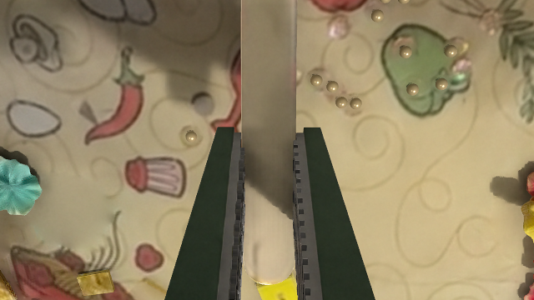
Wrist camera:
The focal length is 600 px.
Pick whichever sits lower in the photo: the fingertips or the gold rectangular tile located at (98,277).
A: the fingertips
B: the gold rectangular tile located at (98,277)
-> B
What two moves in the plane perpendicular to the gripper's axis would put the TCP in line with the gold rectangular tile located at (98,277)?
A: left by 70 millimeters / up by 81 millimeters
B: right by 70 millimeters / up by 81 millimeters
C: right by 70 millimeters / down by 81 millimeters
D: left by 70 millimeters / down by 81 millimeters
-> D
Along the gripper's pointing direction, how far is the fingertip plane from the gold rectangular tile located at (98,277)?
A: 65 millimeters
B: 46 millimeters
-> B
